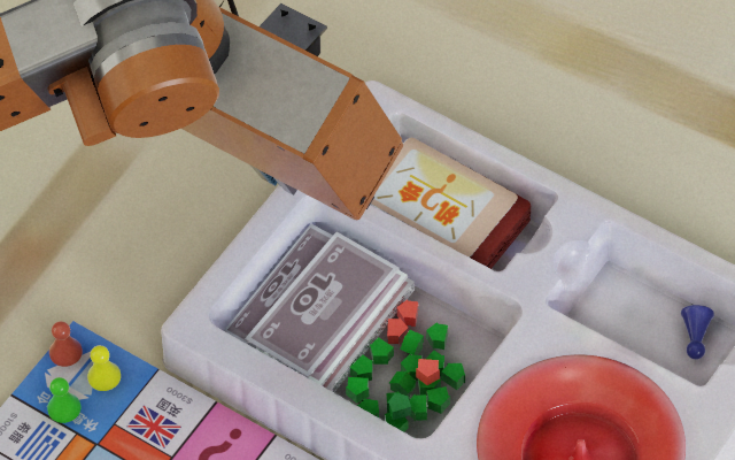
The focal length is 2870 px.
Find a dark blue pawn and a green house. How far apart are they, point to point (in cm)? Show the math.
Dark blue pawn: at (695, 327), depth ≈ 146.1 cm
Green house: at (385, 352), depth ≈ 146.2 cm
Gap across the image ≈ 15.8 cm
Depth gap = 146.2 − 146.1 = 0.1 cm
Straight-line distance = √(gap across the image² + depth gap²) = √(15.8² + 0.1²) = 15.8 cm
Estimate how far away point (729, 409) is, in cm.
141.4
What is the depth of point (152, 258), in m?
1.51
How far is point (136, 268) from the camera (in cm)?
150.9
